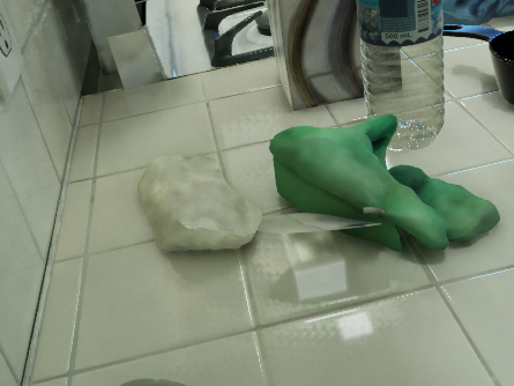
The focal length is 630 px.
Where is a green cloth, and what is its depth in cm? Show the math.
Position in the image: (342, 188)
Edges: (274, 165), (473, 194)
Span in pixels = sqrt((473 - 274)^2 + (194 - 165)^2) = 201 px
Real span: about 14.1 cm
Depth = focal length * real span / span in pixels = 630 * 14.1 / 201 = 44.2 cm
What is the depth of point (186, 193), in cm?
46.4
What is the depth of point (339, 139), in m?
0.458
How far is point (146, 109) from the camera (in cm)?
65.6
